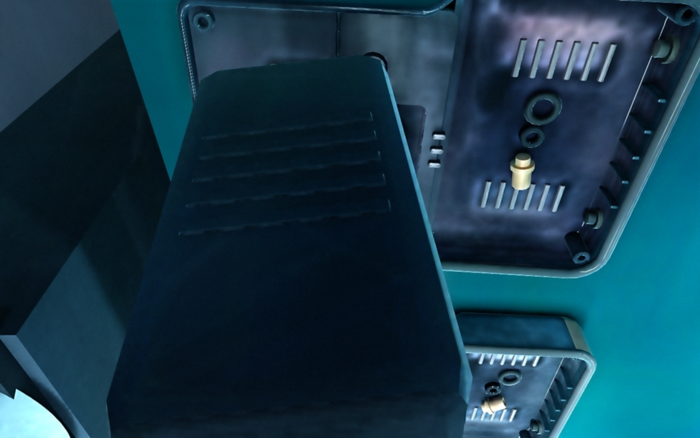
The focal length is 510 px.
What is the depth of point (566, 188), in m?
0.179
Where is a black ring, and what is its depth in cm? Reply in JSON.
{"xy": [547, 119], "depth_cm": 16.0}
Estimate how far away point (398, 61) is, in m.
0.140
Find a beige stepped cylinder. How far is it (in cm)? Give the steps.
Position in the image: (520, 165)
Endpoints: (522, 152), (522, 189)
Size in pixels = 189 - 152 = 37 px
True size ≈ 1.3 cm
Distance = focal length · true size / size in pixels = 510 · 1.3 / 37 = 17.9 cm
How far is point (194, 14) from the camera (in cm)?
13.3
